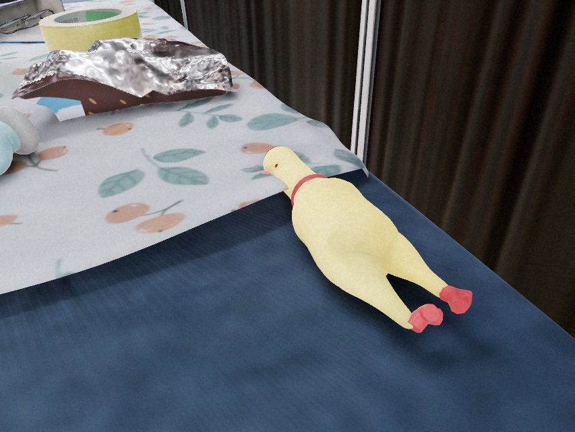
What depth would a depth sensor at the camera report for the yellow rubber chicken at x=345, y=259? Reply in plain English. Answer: Roughly 16.6 cm from the viewpoint.
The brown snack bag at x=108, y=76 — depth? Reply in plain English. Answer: Its depth is about 32.9 cm.
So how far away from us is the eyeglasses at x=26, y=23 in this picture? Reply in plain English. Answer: 64.4 cm, roughly.
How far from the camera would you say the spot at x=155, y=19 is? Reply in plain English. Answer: Depth: 65.5 cm.
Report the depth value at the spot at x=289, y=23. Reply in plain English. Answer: I'd estimate 73.9 cm.
